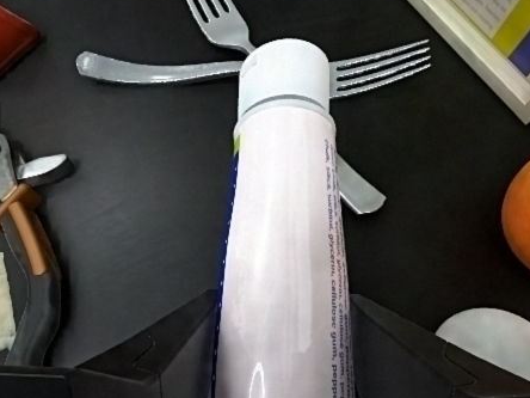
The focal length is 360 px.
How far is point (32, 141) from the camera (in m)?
0.20
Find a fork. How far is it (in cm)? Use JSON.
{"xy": [229, 31], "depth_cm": 20.5}
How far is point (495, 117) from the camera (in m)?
0.19
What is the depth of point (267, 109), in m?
0.10
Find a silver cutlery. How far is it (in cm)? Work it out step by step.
Pixel: (142, 73)
Edge pixels: (76, 66), (233, 76)
Apparent size = √((233 - 76)² + (76 - 66)²) = 157 px
Real size ≈ 8.7 cm
Distance from the camera = focal length · real size / apparent size = 360 · 8.7 / 157 = 19.9 cm
